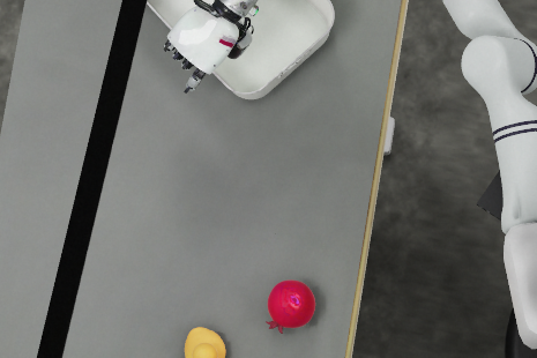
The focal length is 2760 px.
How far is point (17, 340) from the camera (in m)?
4.412
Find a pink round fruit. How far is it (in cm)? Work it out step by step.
Pixel: (295, 300)
Opposite edges: (268, 304), (315, 309)
Apparent span = √((315 − 268)² + (309 − 304)²) = 47 px
Actual span ≈ 7.4 cm
Depth = focal length × actual span ÷ apparent span = 2760 × 7.4 ÷ 47 = 434.6 cm
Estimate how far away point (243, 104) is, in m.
4.465
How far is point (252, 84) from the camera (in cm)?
446.9
